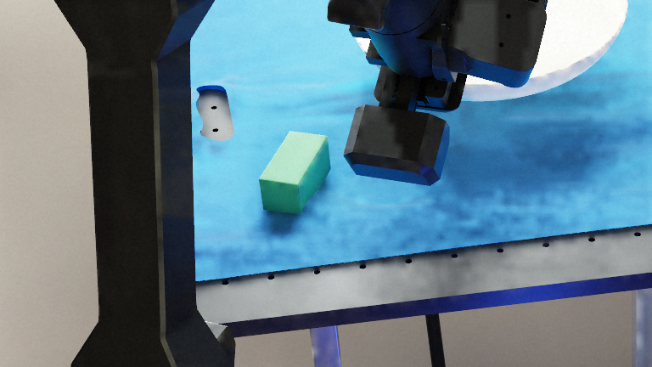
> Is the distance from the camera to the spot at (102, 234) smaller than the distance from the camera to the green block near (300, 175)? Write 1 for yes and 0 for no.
1
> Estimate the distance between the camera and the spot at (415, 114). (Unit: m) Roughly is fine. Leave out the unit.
1.3
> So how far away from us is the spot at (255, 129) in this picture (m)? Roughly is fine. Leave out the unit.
1.4
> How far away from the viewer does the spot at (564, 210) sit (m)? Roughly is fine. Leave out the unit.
1.3
